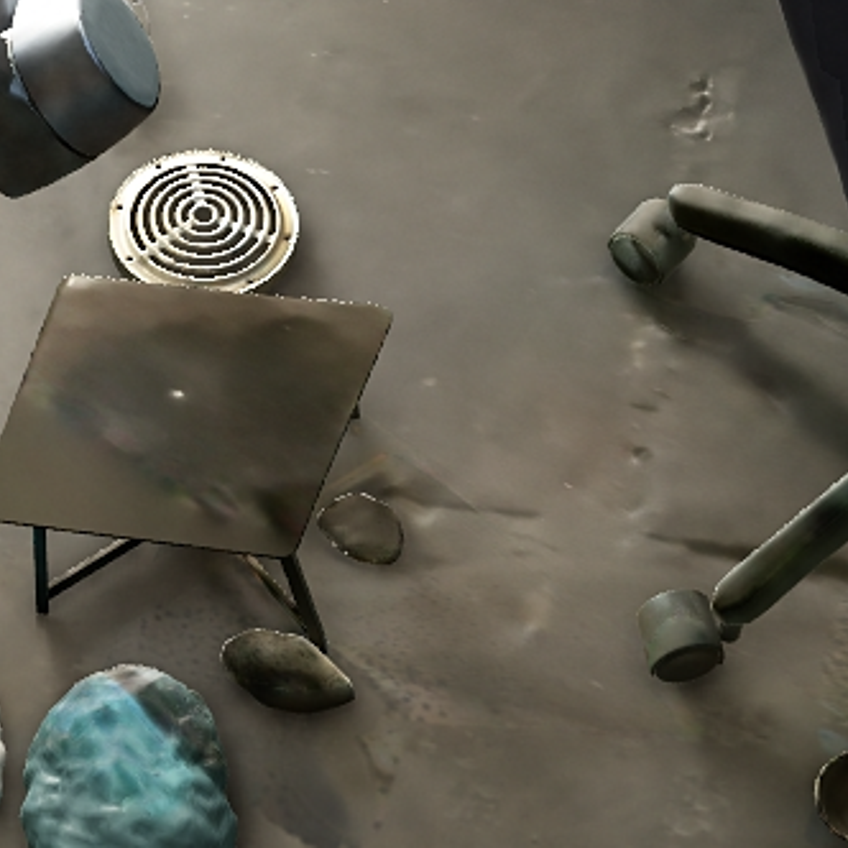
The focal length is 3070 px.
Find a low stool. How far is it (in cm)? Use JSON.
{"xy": [75, 448], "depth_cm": 206.8}
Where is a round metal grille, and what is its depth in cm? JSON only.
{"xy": [266, 274], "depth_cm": 236.8}
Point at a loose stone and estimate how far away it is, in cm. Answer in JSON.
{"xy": [358, 532], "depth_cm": 225.8}
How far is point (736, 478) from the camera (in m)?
2.34
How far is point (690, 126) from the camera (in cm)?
254.6
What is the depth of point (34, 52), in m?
1.81
